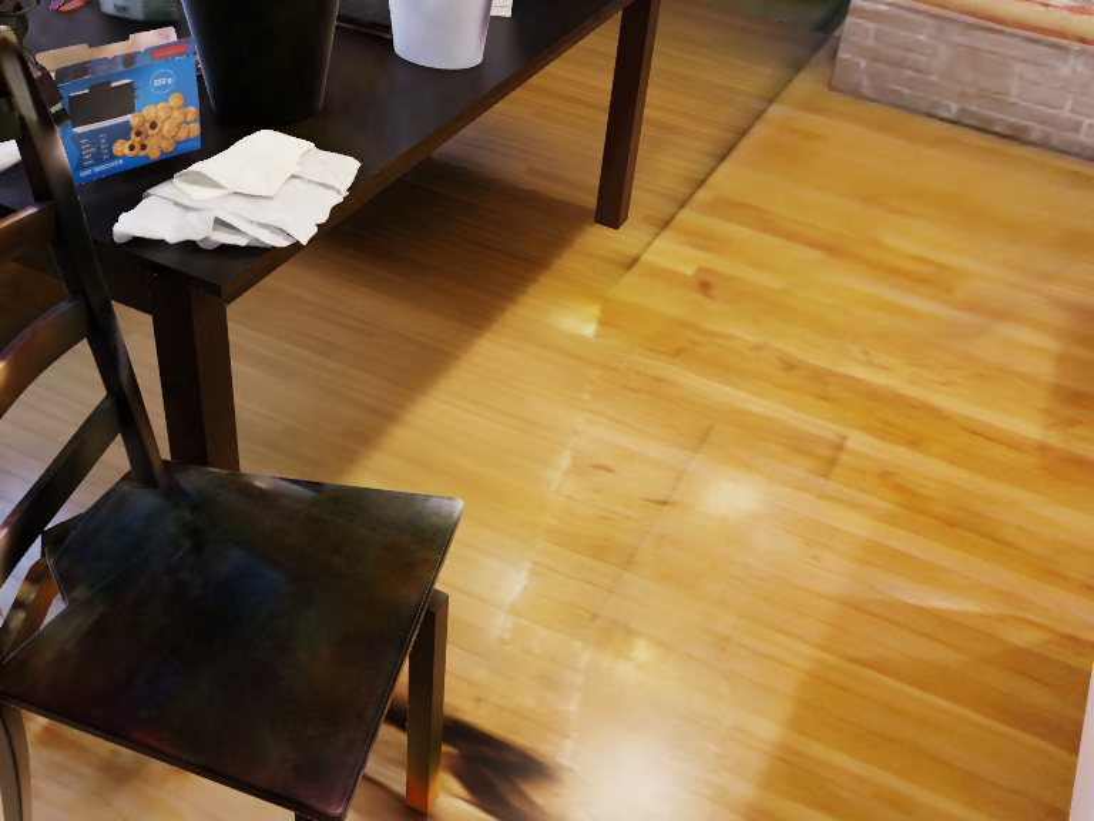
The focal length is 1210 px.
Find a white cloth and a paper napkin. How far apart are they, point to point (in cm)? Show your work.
White cloth: at (155, 207), depth ≈ 158.8 cm
Paper napkin: at (281, 154), depth ≈ 169.7 cm
Difference across the image ≈ 16.8 cm
Depth difference = 169.7 − 158.8 = 10.9 cm
Total distance = √(difference across the image² + depth difference²) = √(16.8² + 10.9²) = 20.0 cm
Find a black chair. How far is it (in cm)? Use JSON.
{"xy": [171, 663], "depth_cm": 141.6}
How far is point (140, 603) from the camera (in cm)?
148.3
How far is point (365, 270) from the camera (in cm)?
295.1
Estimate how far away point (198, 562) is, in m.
1.545
